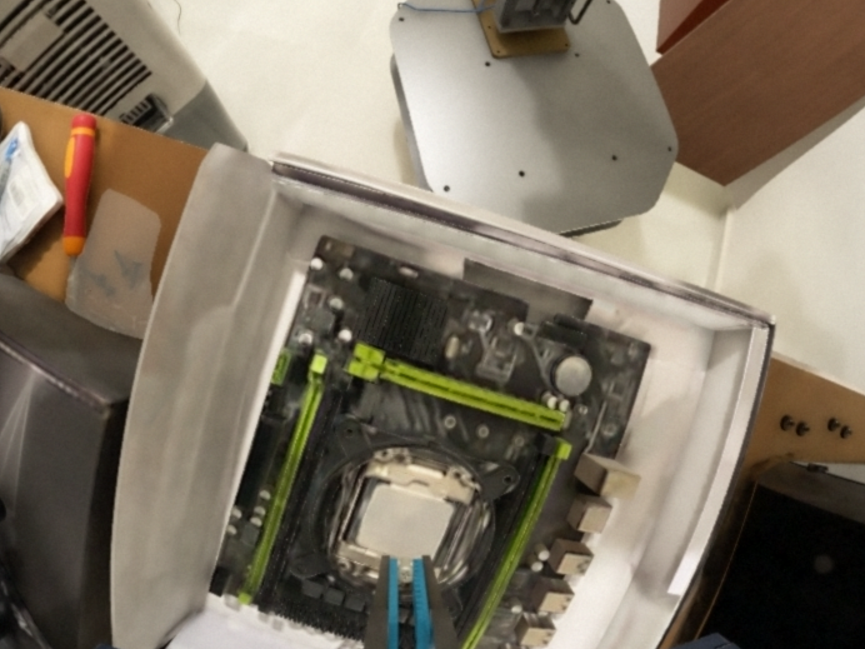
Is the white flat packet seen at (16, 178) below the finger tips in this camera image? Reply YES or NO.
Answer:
NO.
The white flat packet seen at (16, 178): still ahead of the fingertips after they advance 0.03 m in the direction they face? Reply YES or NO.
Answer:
YES.
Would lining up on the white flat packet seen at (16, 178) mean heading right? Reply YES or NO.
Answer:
NO.
